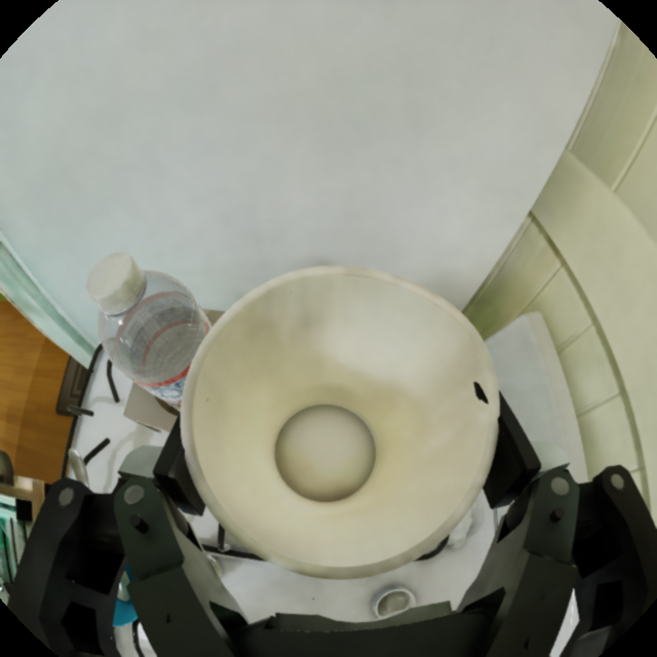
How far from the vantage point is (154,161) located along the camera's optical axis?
0.185 metres

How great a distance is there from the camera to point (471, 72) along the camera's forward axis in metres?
0.135

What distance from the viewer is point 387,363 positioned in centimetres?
12.5

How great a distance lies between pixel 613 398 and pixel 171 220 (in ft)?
1.574

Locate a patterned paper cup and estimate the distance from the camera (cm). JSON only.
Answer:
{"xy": [361, 424], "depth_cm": 16.9}

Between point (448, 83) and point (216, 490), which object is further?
point (448, 83)

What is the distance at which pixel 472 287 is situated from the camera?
13.98 inches

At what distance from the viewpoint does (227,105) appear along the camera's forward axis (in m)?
0.158

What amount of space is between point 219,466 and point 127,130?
246mm

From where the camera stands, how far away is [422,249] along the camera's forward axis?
29.6 cm

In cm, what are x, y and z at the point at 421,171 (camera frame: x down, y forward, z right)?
(-13.3, 21.6, 7.9)

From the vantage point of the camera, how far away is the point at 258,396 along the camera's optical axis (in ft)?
0.389

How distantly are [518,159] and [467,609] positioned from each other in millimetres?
301

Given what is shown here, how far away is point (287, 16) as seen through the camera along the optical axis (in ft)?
0.349

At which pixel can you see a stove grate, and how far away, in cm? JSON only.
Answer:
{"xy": [78, 411], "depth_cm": 24.3}

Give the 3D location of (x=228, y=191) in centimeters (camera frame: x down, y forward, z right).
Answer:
(-11.8, 22.3, -8.6)

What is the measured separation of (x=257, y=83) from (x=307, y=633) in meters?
0.250

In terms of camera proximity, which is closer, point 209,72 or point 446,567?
point 209,72

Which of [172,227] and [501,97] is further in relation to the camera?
[172,227]
